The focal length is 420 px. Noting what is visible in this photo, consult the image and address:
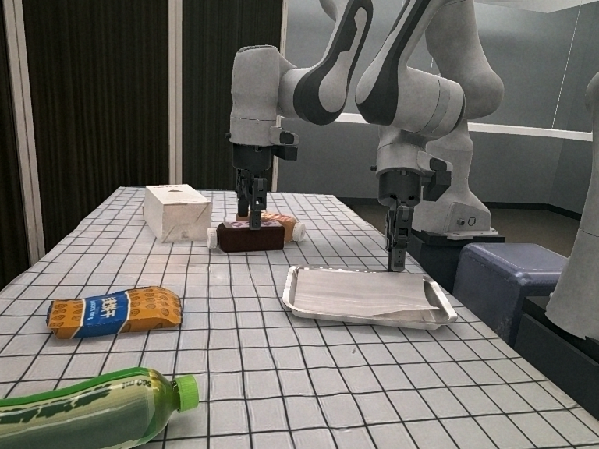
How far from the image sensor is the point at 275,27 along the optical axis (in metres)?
1.810

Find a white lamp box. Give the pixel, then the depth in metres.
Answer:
(168, 224), 0.868 metres

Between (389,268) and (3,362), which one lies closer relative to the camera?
(3,362)

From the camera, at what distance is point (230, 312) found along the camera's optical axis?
61.1 cm

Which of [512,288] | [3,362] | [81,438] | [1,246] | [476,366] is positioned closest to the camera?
[81,438]

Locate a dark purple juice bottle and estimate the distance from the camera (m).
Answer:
(230, 232), 0.835 m

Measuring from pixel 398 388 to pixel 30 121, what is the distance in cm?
119.0

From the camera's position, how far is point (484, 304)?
0.868m

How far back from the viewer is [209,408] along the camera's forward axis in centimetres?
41.9

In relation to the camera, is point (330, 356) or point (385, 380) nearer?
point (385, 380)

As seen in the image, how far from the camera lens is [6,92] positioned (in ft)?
3.623

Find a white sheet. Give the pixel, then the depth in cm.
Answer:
[406,295], 69.9 cm

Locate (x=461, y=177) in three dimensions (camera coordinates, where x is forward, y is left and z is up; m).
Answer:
(1.014, -0.387, 0.113)

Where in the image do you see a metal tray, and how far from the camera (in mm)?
(420, 316), 641 mm

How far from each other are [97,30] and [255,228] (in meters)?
0.908

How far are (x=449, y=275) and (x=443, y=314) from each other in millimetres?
471

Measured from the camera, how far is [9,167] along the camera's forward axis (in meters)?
1.149

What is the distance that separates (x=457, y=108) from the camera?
0.674 metres

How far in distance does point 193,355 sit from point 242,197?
44.7 centimetres

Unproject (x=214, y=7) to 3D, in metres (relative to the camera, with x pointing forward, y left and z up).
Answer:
(1.584, 0.319, 0.811)

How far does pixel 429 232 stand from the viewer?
103.3cm
